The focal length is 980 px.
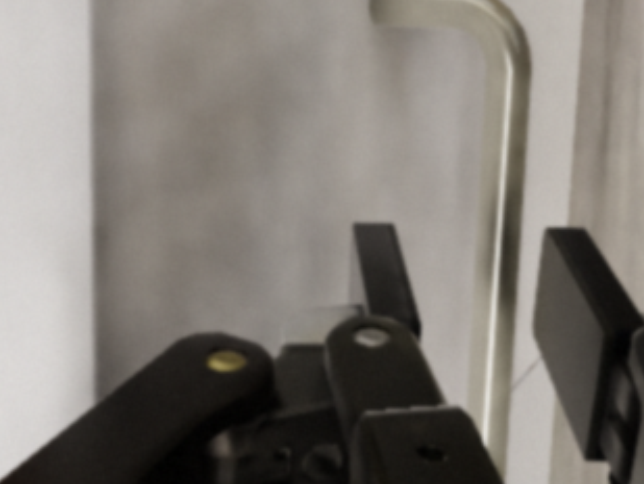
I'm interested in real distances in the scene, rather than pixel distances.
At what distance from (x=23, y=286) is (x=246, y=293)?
0.129ft

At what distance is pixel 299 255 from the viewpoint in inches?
6.72

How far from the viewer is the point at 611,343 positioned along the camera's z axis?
0.442 feet

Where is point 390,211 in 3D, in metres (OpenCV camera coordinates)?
(0.014, -0.006, 0.205)

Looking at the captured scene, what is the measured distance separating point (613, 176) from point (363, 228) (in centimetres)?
77.3

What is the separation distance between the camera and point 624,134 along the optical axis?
0.877 meters

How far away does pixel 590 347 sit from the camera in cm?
14.1

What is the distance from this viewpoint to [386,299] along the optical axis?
13.9cm

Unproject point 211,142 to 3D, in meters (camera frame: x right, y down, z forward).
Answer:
(-0.016, -0.014, 0.142)

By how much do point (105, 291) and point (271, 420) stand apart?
2.7 centimetres

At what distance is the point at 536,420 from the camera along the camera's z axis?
0.804 metres

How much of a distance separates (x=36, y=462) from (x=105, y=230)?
33 mm

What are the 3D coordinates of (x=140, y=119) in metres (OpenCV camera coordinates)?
(-0.024, -0.016, 0.126)

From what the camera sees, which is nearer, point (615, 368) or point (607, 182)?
point (615, 368)

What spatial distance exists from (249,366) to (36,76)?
44mm

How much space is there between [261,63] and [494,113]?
0.047m

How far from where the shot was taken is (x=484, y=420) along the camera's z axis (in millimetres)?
188

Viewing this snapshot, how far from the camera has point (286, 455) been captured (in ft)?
0.405

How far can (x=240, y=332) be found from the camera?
15.7 centimetres
